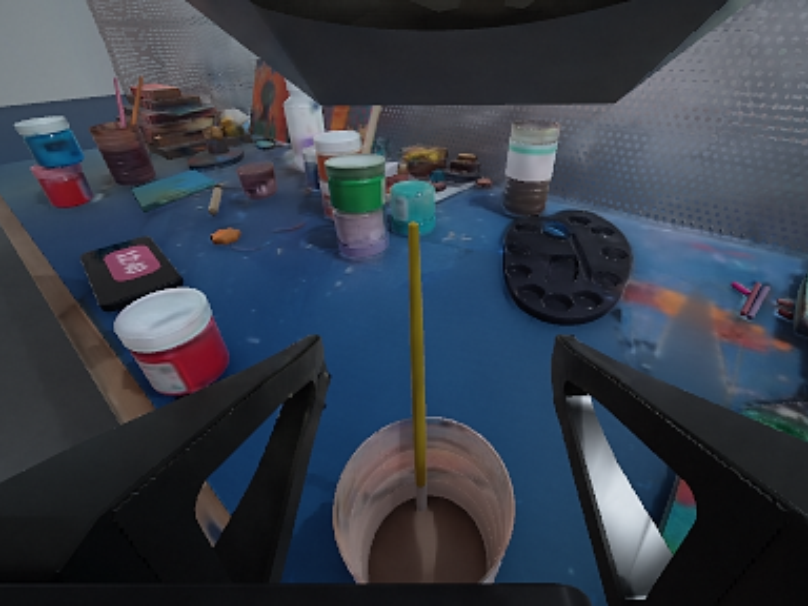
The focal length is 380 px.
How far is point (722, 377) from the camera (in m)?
0.29
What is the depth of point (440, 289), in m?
0.39
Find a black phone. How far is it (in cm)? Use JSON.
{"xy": [142, 257], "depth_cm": 43.7}
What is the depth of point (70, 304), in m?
0.39
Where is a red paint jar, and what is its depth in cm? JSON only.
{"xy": [196, 358], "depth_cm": 27.0}
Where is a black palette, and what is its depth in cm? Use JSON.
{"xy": [583, 264], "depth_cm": 41.9}
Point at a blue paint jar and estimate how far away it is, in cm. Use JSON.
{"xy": [57, 152], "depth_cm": 55.3}
